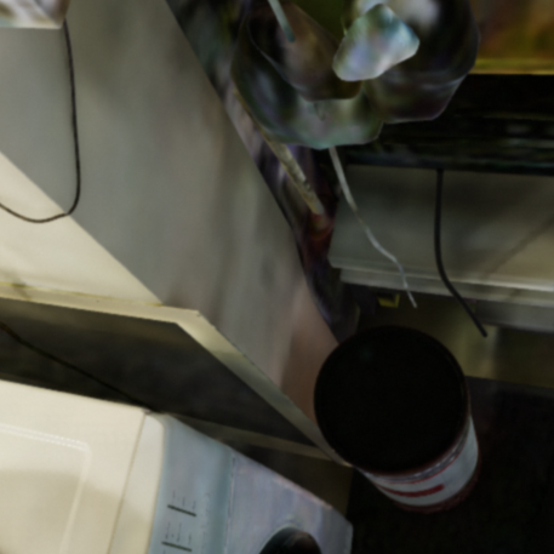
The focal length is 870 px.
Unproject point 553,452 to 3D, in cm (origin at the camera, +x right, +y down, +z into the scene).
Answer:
(51.3, 33.1, 168.5)

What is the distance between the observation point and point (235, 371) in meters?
1.109

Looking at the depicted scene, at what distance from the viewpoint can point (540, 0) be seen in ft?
3.112

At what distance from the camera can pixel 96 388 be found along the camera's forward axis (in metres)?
1.573

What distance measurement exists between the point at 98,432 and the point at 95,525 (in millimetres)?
86

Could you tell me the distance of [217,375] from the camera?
1.182m

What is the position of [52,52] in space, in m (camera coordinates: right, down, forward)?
(-0.171, -0.170, 0.646)

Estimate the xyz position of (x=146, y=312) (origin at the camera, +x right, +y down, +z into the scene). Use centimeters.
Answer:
(-14.0, 3.7, 91.1)

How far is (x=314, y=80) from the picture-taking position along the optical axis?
2.594 ft

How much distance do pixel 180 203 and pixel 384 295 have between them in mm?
958

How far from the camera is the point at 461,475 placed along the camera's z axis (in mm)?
1485

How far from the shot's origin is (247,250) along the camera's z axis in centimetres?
114.0

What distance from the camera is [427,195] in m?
1.247

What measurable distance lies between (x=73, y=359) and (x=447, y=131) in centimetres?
64.6

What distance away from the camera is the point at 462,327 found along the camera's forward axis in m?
1.815

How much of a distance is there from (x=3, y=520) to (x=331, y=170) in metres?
0.718
